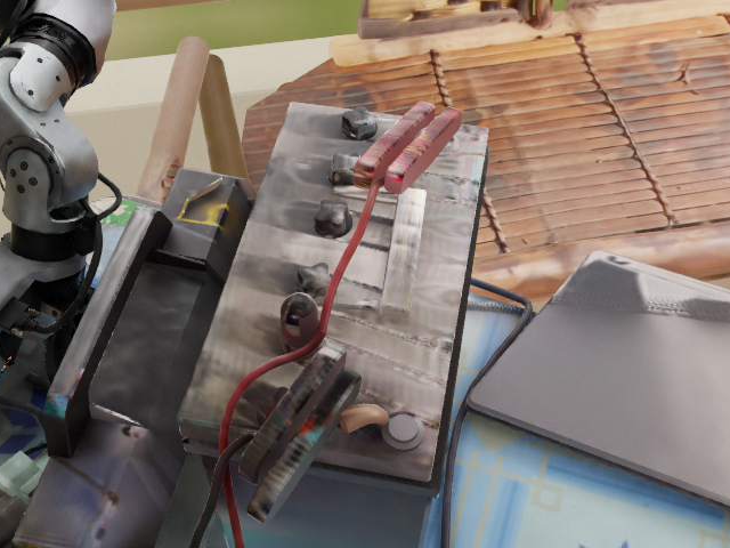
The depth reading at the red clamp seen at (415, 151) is 52.2 centimeters.
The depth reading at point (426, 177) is 56.9 centimeters.
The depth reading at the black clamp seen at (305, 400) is 44.2 centimeters.
